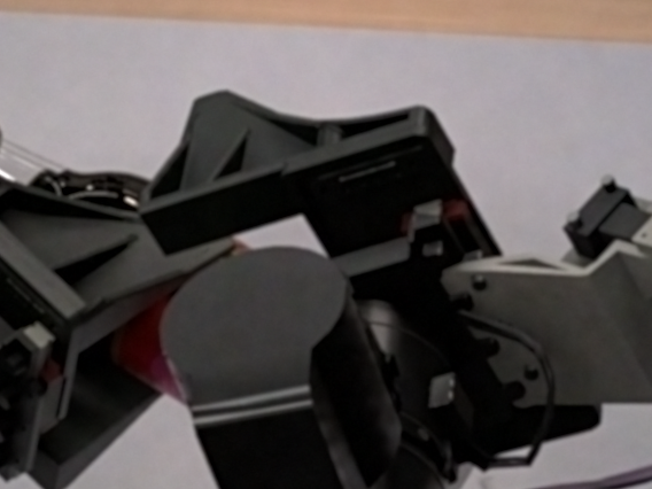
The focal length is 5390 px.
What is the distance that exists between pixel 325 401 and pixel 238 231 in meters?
0.144

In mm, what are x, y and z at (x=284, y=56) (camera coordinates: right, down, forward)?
(-17, -78, 2231)

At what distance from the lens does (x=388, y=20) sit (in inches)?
88.92

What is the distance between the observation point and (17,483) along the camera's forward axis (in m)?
2.115

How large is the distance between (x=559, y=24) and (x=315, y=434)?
70.9 centimetres

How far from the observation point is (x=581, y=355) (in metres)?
1.668

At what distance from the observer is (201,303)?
157.7 cm

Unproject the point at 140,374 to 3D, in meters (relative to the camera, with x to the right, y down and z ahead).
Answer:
(-0.067, 0.047, 1.938)

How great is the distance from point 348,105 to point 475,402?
0.519m

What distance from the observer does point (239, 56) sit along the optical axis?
7.345 feet

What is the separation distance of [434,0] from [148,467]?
0.891ft

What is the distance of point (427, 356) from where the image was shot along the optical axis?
5.453 ft

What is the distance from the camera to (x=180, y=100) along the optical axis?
7.322 feet

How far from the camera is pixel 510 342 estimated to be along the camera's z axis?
1678 mm

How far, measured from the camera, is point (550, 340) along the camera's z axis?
1669 mm

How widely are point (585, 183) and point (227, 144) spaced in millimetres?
433

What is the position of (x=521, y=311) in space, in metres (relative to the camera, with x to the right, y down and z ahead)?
(0.060, 0.021, 1.664)
